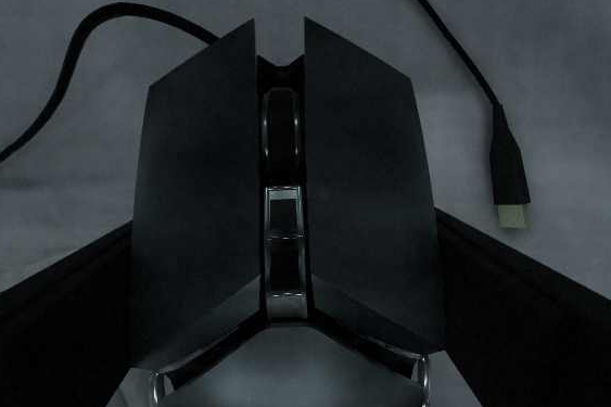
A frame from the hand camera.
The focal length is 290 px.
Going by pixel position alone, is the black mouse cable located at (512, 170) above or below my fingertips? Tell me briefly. In the photo, the black mouse cable located at (512, 170) is above the fingertips.
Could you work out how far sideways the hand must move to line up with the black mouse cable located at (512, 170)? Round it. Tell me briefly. Best guess: 11 cm right.
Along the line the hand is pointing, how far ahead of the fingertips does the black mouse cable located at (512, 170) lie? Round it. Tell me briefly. 6 cm or so.
